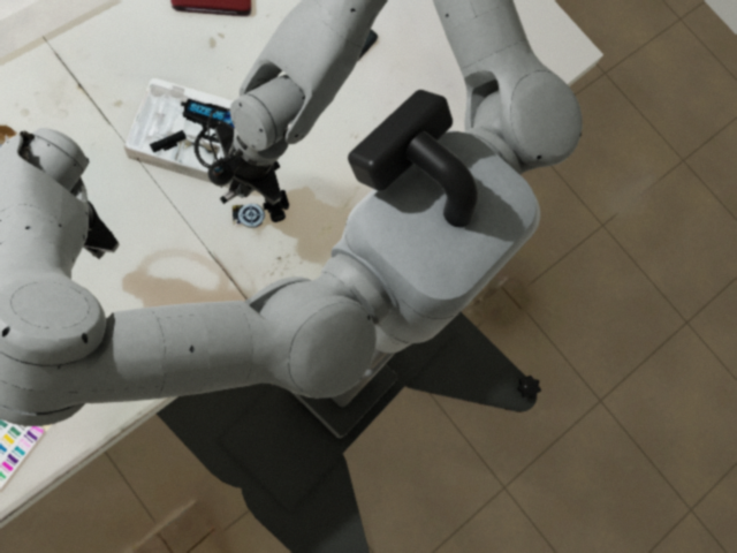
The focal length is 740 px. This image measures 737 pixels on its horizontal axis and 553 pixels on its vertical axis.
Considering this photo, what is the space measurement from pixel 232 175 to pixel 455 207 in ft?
1.463

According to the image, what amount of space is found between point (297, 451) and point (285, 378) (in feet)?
3.970

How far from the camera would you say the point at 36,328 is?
626 millimetres

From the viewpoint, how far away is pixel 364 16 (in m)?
0.945

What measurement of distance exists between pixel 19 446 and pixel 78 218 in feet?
1.732

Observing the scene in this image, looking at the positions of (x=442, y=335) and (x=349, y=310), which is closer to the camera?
(x=349, y=310)

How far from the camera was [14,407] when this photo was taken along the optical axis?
0.654 meters

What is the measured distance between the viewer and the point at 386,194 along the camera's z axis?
82.6cm

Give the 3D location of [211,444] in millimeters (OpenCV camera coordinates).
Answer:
(-405, 432, 1911)

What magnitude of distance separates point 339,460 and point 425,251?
4.119 ft

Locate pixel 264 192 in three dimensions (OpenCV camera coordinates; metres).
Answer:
(-0.163, -0.130, 1.157)

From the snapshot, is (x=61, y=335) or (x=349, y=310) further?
(x=349, y=310)

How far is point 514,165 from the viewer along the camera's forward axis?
0.907 meters

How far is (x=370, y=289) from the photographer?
82.6 cm

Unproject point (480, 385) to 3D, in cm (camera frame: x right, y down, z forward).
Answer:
(31.2, 30.2, 205.8)

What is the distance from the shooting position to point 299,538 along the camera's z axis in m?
1.875

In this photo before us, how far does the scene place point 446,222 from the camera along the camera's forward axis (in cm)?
81.9

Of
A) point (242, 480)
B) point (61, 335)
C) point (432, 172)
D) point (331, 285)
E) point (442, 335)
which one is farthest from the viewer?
point (442, 335)

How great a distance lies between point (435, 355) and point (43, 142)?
53.83 inches

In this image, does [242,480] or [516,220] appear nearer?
[516,220]

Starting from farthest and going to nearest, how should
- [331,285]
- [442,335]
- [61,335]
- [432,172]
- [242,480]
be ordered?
1. [442,335]
2. [242,480]
3. [331,285]
4. [432,172]
5. [61,335]

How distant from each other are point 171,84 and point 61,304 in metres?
0.805

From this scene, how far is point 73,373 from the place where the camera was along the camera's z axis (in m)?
0.648
